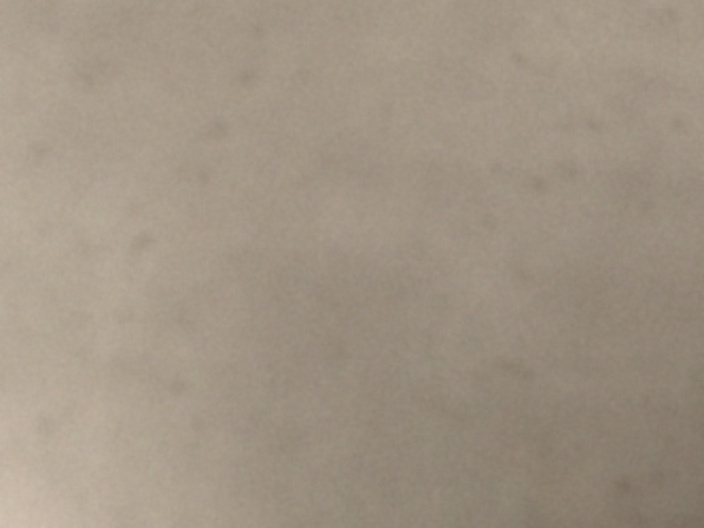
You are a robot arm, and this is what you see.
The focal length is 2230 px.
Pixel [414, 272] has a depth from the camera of 225 millimetres.
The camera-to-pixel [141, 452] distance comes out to 215 millimetres.
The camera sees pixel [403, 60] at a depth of 235 millimetres.
